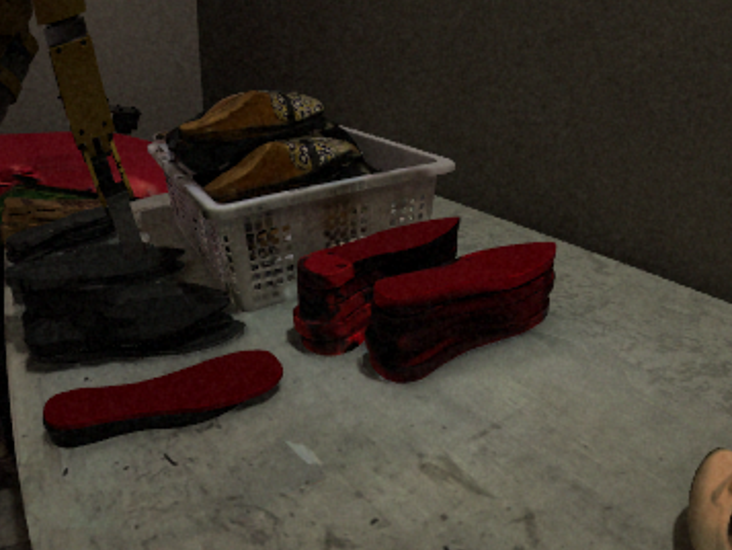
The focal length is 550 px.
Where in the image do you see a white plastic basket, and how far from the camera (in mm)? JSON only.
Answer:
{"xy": [312, 214], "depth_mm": 644}

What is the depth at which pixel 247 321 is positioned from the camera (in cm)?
64.1

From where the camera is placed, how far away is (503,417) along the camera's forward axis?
47.2 cm

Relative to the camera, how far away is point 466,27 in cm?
85.6

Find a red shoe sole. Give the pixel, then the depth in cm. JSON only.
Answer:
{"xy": [173, 390], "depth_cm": 49.2}

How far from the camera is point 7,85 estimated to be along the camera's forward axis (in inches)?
20.61

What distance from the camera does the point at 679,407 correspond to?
452 millimetres

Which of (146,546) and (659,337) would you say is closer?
(146,546)

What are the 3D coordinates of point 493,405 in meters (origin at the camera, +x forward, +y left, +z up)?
(0.489, -0.115, -0.121)

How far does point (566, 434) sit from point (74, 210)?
2.918 feet

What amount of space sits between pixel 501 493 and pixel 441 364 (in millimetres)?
176

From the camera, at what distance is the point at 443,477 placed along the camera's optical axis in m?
0.413

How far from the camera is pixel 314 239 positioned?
66.1 centimetres

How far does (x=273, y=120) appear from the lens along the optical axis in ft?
2.189

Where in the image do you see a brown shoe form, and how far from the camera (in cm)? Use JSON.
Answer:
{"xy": [251, 109], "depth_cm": 65.0}

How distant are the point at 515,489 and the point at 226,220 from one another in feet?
1.318

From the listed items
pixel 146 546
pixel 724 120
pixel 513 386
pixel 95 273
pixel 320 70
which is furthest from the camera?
pixel 320 70

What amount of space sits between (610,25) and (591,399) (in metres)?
0.495

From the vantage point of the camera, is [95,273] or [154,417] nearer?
[154,417]

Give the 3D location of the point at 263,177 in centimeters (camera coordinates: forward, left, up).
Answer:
(66.0, 12.7, 11.8)
